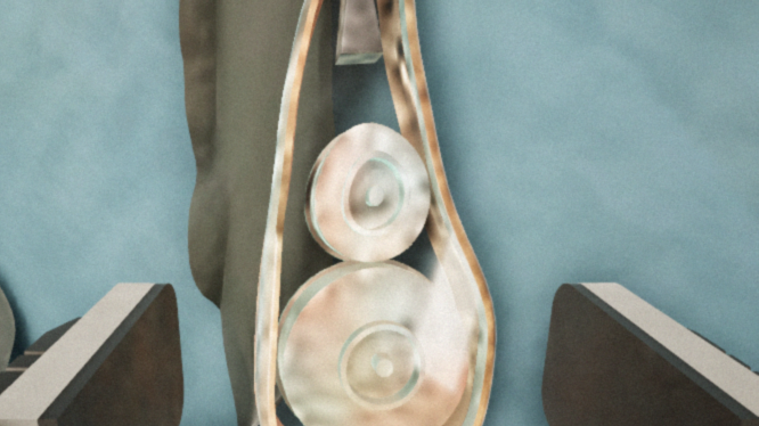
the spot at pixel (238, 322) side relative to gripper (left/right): left
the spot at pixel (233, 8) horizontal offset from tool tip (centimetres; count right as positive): -2.2
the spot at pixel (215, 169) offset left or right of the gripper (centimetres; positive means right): -2.6
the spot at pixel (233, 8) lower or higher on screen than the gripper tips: higher
